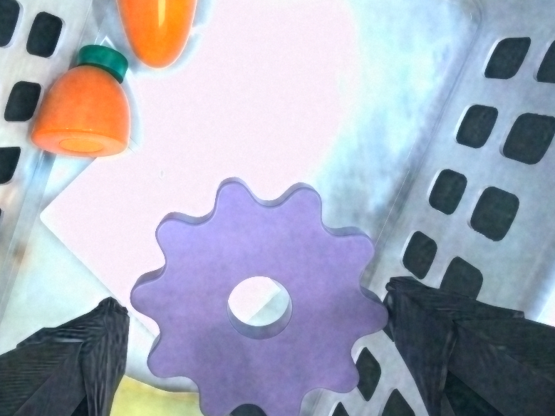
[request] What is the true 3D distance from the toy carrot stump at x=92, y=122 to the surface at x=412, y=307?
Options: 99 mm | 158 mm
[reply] 158 mm
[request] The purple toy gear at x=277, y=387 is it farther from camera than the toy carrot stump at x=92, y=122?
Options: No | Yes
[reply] No
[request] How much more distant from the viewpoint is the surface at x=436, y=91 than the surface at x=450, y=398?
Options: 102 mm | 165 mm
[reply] 165 mm
